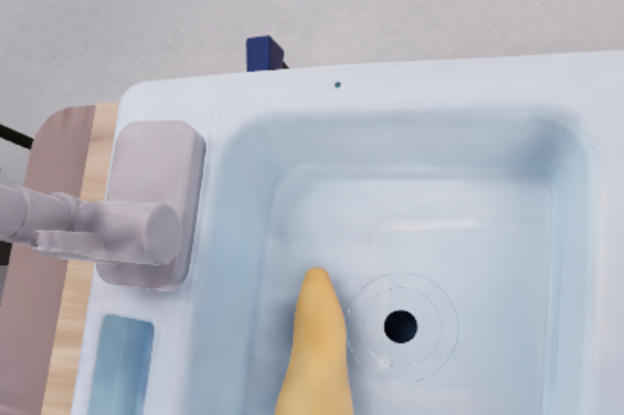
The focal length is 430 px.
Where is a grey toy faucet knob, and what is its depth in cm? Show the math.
Location: (106, 221)
Opposite edges: (103, 259), (108, 201)
Size in the image = sqrt((108 - 103)^2 + (259 - 201)^2) = 58 px
Real size: about 2.3 cm
Depth = focal length * real size / size in the image = 430 * 2.3 / 58 = 17.1 cm
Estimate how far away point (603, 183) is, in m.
0.172
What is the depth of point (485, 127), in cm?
20.0
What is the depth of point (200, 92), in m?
0.231
